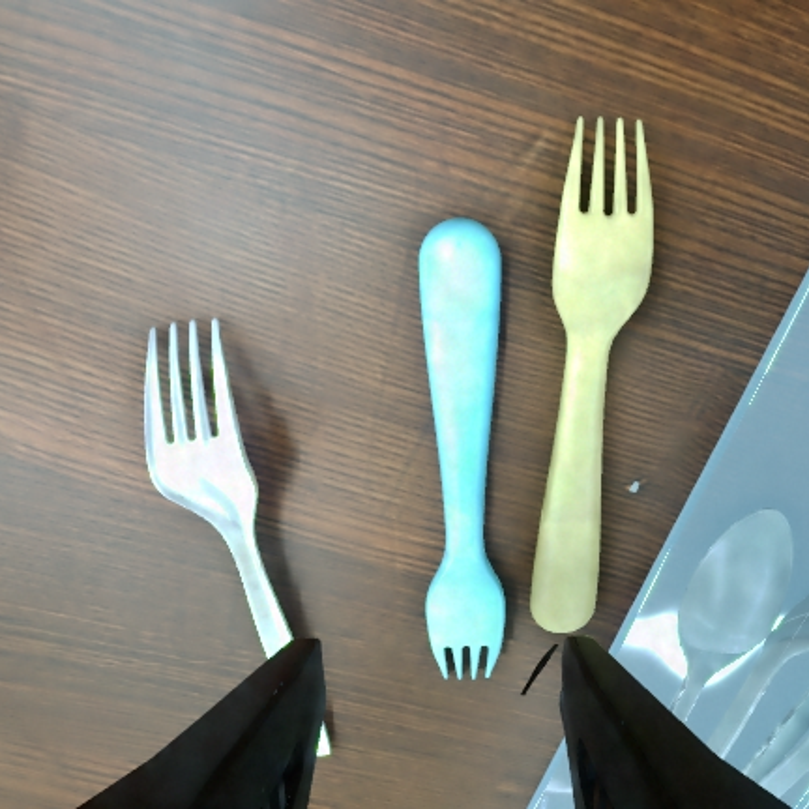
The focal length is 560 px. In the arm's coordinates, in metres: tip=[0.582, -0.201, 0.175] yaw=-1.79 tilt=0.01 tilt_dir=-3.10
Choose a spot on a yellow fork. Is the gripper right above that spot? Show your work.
Yellow fork: at (617, 253)
Spot straight below the gripper: (447, 459)
Error right in the image ≈ 0.044 m
Error up in the image ≈ 0.061 m
Image right, in the arm's axes = (cos(yaw), sin(yaw)) = (cos(-1.79), sin(-1.79)) = (-0.217, -0.976)
Image up, in the arm's axes = (-sin(yaw), cos(yaw)) = (0.976, -0.217)
Move = error right × image right + error up × image up = 0.044 × (-0.217, -0.976) + 0.061 × (0.976, -0.217) = (0.050, -0.056) m
Target = tip + move = (0.582, -0.201) + (0.050, -0.056) = (0.632, -0.257) m
Distance to move = √(0.050² + (-0.056)²) = 0.075 m
Lined up (within 0.02 m)? 0.075 ≥ 0.02, so no
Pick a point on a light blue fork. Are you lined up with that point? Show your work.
Light blue fork: at (459, 382)
Spot straight below the gripper: (447, 459)
Error right in the image ≈ 0.004 m
Error up in the image ≈ 0.024 m
Image right, in the arm's axes = (cos(yaw), sin(yaw)) = (cos(-1.79), sin(-1.79)) = (-0.217, -0.976)
Image up, in the arm's axes = (-sin(yaw), cos(yaw)) = (0.976, -0.217)
Move = error right × image right + error up × image up = 0.004 × (-0.217, -0.976) + 0.024 × (0.976, -0.217) = (0.023, -0.009) m
Target = tip + move = (0.582, -0.201) + (0.023, -0.009) = (0.605, -0.210) m
Distance to move = √(0.023² + (-0.009)²) = 0.025 m
Lined up (within 0.02 m)? 0.025 ≥ 0.02, so no
